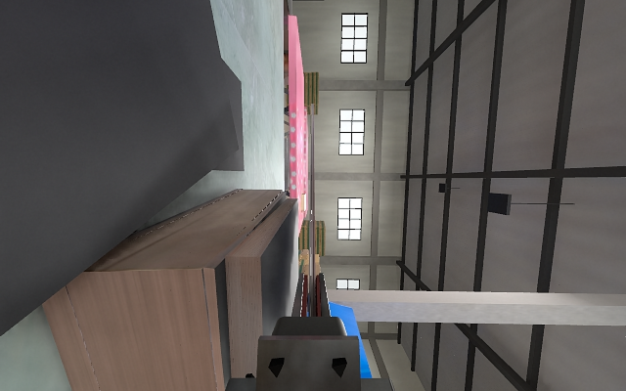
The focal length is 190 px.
**Question:** I need the actual distance from point 212,163 to point 82,72, not the on-screen one.
**Answer:** 18.3 centimeters

**Question:** How far into the scene is point 115,88, counting from the camera?
**Answer:** 16.4 centimeters

**Question:** Along the viewing direction, how far away is point 113,218?
**Answer:** 16.3 centimeters

